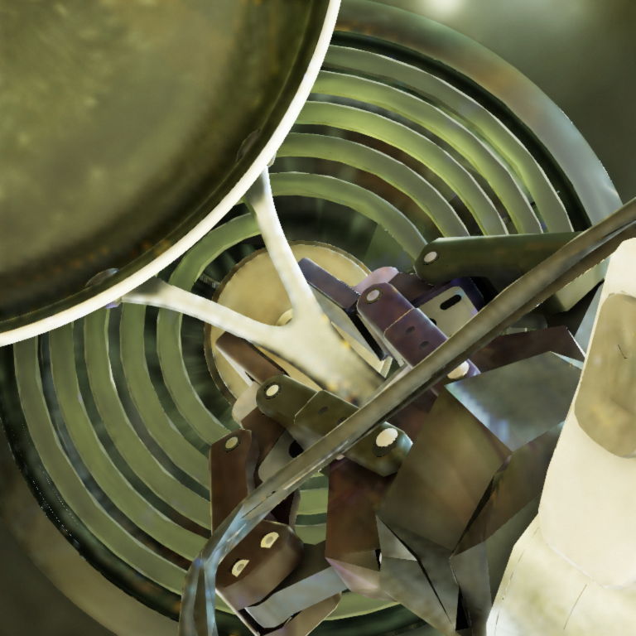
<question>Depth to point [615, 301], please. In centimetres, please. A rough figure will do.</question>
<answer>39</answer>
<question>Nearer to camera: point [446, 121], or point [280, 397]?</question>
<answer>point [280, 397]</answer>
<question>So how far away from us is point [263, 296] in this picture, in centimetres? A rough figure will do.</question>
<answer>65</answer>
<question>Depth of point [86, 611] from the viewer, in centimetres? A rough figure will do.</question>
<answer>64</answer>
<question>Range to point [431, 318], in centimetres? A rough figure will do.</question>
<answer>54</answer>
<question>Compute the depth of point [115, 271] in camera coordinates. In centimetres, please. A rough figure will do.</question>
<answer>57</answer>
